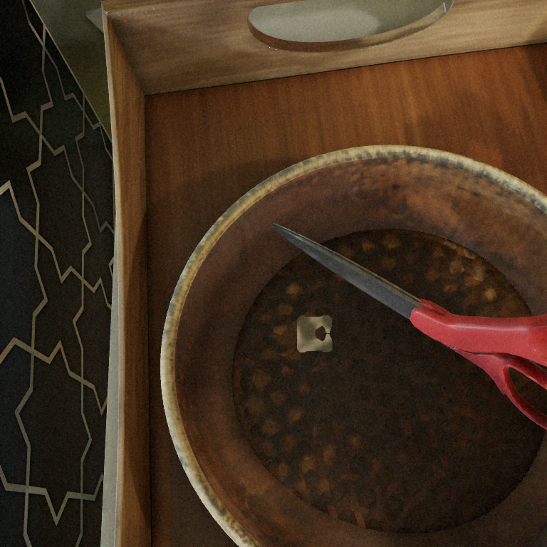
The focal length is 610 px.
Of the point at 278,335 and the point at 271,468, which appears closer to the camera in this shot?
the point at 271,468

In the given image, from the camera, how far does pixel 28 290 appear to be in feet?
1.67

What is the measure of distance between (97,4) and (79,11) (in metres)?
0.02

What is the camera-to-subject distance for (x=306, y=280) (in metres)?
0.39

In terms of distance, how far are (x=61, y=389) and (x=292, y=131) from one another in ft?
1.00

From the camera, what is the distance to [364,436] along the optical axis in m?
0.35

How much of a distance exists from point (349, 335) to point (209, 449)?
0.351 feet

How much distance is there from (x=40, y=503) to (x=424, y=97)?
422 mm

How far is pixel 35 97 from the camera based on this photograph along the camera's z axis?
58.3cm

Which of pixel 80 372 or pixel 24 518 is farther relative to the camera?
pixel 80 372

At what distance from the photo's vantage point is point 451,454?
344 mm

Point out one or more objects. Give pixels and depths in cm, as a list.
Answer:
- bread tag [308, 323]: 37.9 cm

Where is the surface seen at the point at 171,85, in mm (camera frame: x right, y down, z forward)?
(-77, -141, 462)

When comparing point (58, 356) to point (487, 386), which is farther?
point (58, 356)

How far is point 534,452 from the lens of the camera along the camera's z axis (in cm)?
33.9

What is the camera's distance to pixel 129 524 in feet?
1.06

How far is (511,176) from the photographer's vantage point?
0.35 m

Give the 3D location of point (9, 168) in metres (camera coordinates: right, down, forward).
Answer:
(-0.217, -0.086, 0.506)
